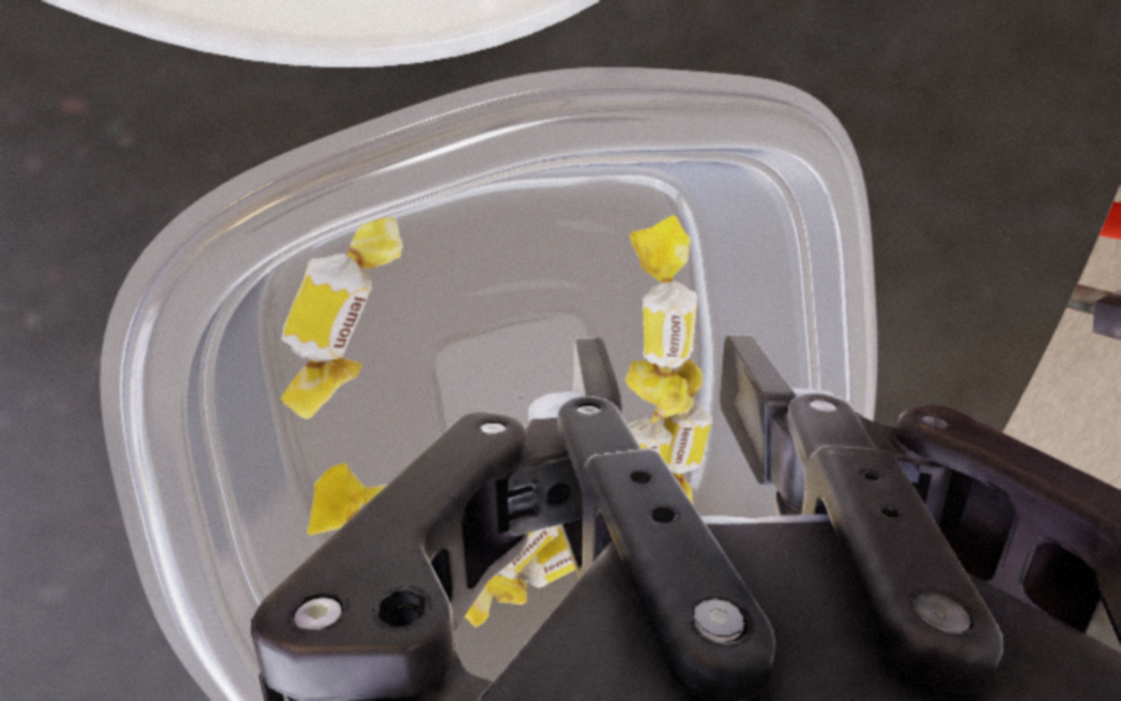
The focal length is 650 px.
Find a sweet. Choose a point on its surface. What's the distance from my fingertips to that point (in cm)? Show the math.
Where the fingertips would meet: pixel (662, 370), depth ≈ 17.2 cm
Sweet: pixel (651, 246), depth ≈ 18.3 cm
Ahead = object depth − fingertip depth = 18.3 − 17.2 = 1.1 cm
Right of the fingertips ≈ -0.1 cm
Down from the fingertips ≈ -3.5 cm
Straight-line distance = √(ahead² + right² + down²) = √(1.1² + (-0.1)² + (-3.5)²) = 3.7 cm
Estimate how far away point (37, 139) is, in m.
0.136
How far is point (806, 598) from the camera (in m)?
0.083
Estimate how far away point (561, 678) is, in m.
0.073
